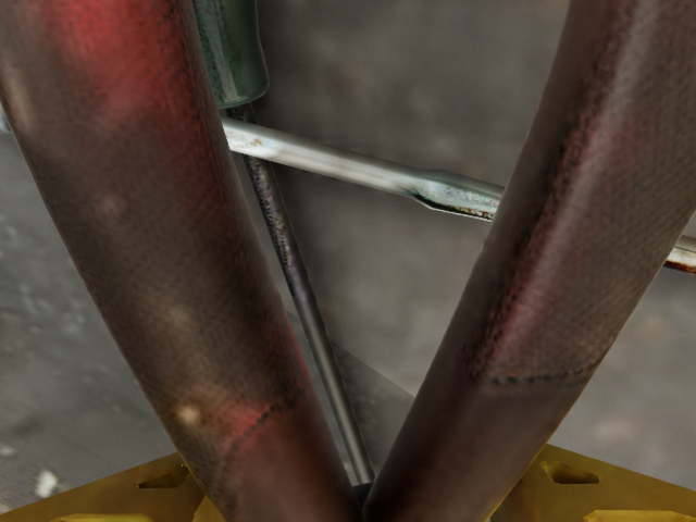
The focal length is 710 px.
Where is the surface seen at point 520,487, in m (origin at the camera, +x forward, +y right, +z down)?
(0.080, 0.019, 0.026)

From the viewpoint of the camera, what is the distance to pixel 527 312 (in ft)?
0.208

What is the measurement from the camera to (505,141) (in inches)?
5.62

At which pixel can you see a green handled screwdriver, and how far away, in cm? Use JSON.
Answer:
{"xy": [327, 374], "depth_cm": 16.1}

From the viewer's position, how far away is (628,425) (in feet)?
0.585

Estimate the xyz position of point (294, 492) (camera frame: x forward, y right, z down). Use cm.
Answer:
(7.4, -0.6, 2.4)

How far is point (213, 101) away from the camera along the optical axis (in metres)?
0.064

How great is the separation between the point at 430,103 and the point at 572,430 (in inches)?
3.66

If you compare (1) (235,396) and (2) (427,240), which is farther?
(2) (427,240)

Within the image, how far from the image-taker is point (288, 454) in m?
0.072

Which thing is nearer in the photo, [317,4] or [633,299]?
[633,299]

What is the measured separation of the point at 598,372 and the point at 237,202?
0.131 m

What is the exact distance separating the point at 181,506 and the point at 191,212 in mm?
35

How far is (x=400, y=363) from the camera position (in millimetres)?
168

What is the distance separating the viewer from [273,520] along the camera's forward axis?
0.076 m

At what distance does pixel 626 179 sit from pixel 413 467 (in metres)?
0.040

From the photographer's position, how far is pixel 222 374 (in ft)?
0.214
